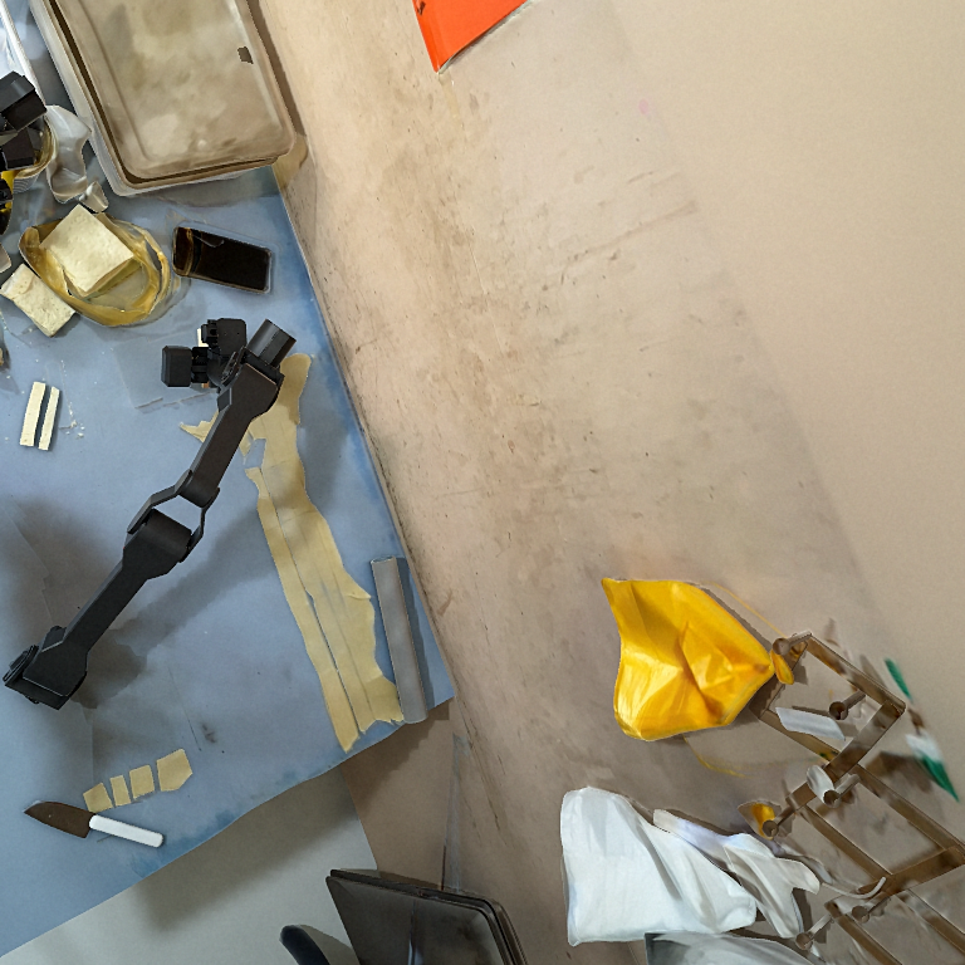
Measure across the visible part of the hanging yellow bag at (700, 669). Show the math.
True span: about 17.0 cm
Endpoints: (692, 585), (707, 728)
Span in the image = sqrt((707 - 692)^2 + (728 - 585)^2) = 144 px
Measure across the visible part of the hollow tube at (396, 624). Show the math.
True span: about 31.0 cm
Endpoints: (382, 556), (417, 722)
Span in the image = sqrt((417 - 382)^2 + (722 - 556)^2) = 170 px
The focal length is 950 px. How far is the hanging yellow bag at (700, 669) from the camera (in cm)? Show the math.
Depth = focal length * true span / span in the image = 950 * 17.0 / 144 = 112.2 cm
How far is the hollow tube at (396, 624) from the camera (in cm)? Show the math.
Depth = focal length * true span / span in the image = 950 * 31.0 / 170 = 173.2 cm
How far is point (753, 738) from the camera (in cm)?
120.5
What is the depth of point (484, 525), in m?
1.54
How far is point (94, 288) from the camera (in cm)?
149.5
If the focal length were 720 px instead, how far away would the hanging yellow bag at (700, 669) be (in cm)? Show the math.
Depth = focal length * true span / span in the image = 720 * 17.0 / 144 = 85.0 cm
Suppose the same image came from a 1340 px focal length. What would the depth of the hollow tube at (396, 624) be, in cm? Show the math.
Depth = focal length * true span / span in the image = 1340 * 31.0 / 170 = 244.4 cm
